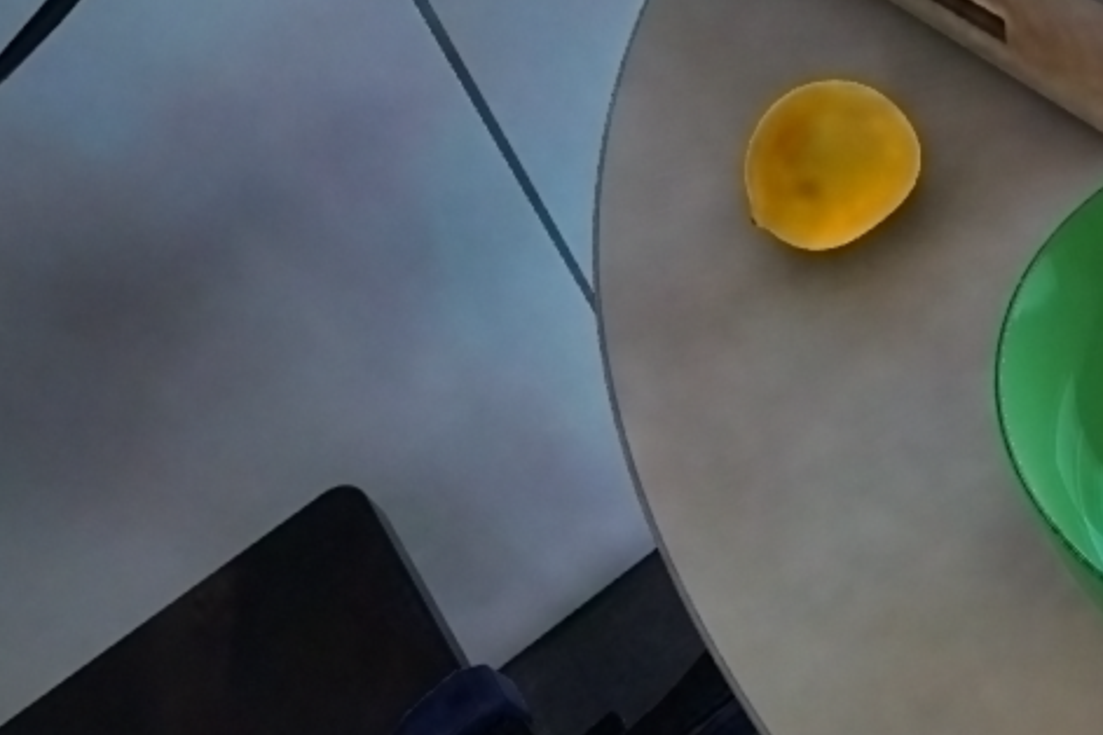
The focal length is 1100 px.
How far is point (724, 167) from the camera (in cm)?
45.1
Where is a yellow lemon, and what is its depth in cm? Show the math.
Pixel: (813, 143)
Edge pixels: (764, 226), (890, 100)
Size in the image = √((890 - 764)² + (226 - 100)²) = 178 px
Real size ≈ 5.9 cm
Depth = focal length · real size / size in the image = 1100 · 5.9 / 178 = 36.5 cm
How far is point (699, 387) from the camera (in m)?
0.399
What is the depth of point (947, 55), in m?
0.443
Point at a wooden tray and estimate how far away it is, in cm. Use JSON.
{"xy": [1057, 12], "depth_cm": 37.6}
